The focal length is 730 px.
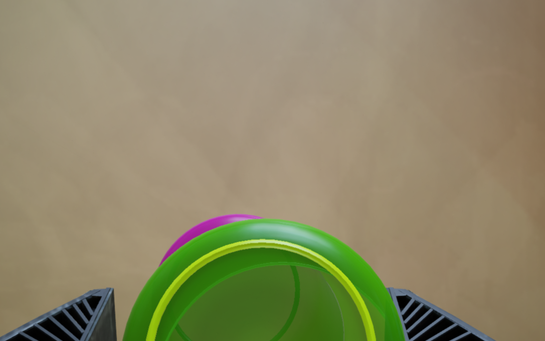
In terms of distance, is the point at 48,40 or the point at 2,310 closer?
the point at 2,310

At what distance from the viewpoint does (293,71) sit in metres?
0.37

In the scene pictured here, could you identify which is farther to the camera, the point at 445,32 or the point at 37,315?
the point at 445,32

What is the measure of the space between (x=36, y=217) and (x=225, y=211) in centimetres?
9.0

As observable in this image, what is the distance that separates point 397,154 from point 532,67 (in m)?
0.08

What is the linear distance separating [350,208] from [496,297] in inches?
2.98

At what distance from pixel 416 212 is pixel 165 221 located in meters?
0.12

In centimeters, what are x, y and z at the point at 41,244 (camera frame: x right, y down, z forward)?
(-10.8, 3.4, 34.4)

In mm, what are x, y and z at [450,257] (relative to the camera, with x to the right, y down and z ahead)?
(81, 39, 329)

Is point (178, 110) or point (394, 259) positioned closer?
point (394, 259)

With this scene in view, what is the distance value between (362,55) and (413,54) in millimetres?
26

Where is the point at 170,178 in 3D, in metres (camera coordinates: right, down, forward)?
(-0.049, 0.004, 0.353)

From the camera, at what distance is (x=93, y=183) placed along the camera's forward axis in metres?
0.35

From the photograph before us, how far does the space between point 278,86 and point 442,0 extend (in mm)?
99

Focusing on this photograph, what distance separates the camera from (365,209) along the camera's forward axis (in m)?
0.34

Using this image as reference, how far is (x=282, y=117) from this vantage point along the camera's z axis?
0.36 m

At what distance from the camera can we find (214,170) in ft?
1.16

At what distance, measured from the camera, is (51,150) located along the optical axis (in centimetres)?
36.2

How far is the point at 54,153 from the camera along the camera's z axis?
0.36 metres

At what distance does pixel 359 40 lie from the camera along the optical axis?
0.37 meters

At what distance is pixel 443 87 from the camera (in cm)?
36.1
